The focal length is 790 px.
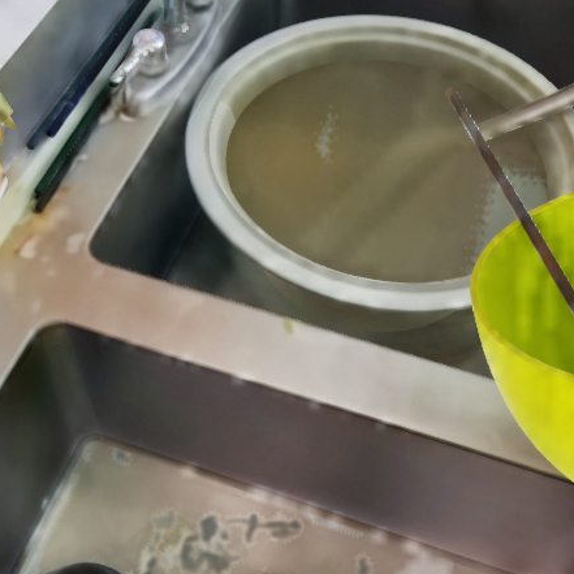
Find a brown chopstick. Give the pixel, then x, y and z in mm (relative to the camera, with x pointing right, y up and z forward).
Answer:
[526,221], at (144, 39, 479)

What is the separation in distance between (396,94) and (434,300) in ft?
0.901

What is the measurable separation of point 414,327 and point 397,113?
8.24 inches

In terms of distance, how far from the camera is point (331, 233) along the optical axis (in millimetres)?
684

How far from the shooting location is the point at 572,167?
71.3 centimetres

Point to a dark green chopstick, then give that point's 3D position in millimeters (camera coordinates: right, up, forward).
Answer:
(46, 181), at (-182, 80, 596)

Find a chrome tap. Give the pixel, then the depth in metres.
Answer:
(155, 82), 0.651 metres

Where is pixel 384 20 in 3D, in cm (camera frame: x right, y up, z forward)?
(10.0, 27.3, 81.5)

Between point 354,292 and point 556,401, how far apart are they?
0.255m

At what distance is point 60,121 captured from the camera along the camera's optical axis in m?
0.625

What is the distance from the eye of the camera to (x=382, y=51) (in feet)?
2.690

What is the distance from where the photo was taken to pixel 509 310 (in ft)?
1.616

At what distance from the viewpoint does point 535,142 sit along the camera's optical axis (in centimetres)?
76.2

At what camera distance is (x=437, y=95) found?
0.797 meters

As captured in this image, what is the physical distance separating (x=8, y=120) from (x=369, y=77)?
402 millimetres

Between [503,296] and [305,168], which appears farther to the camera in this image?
[305,168]

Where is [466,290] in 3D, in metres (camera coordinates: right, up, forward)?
(0.139, -0.003, 0.616)

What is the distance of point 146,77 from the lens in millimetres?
647

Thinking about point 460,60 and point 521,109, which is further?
point 460,60

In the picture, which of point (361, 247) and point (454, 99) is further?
point (361, 247)
